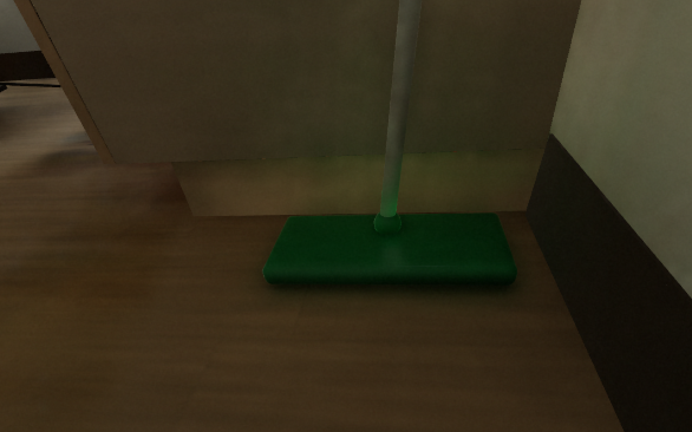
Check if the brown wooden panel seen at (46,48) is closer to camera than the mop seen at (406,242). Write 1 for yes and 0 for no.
0

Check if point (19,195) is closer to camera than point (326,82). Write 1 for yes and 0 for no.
0

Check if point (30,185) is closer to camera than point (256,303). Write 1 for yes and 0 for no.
0

